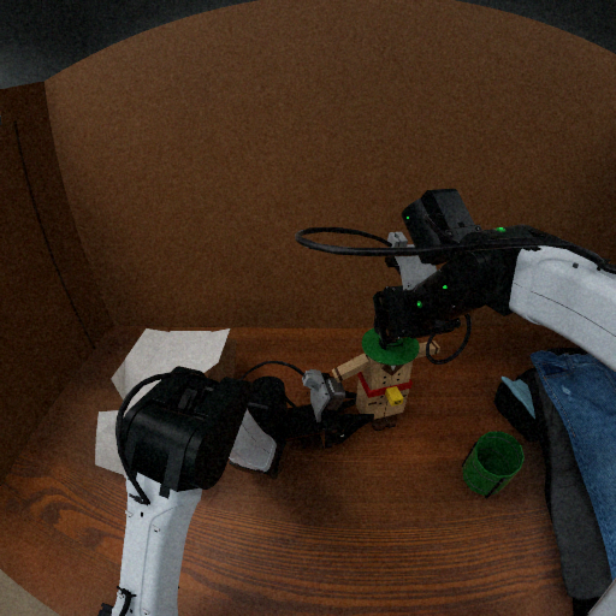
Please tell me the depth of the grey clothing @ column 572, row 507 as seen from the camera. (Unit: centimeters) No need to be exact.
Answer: about 33 cm
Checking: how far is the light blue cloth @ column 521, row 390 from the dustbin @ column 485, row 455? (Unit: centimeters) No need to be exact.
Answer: about 19 cm
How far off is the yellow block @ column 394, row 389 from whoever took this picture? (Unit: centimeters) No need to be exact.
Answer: about 51 cm
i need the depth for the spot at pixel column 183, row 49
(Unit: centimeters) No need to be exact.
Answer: about 48 cm
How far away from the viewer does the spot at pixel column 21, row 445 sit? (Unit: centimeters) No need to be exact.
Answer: about 50 cm
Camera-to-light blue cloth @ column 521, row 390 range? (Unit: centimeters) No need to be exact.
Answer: about 57 cm
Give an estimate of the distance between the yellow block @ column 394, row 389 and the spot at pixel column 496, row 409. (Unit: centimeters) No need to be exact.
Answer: about 27 cm
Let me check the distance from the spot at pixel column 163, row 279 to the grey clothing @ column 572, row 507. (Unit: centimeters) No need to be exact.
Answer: about 104 cm
